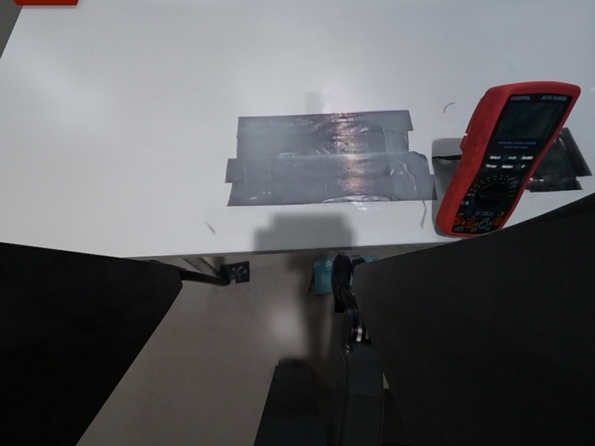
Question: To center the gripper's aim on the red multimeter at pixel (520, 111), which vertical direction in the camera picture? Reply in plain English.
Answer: Up, in the image.

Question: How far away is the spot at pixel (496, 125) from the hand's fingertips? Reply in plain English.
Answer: 299 millimeters away.

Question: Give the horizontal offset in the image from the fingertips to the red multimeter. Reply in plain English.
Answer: Should be 245 millimeters right.

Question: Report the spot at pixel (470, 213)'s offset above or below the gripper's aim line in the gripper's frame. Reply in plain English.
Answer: It's 59 millimeters down.

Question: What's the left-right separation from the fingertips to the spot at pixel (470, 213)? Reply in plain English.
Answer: Probably 241 millimeters right.

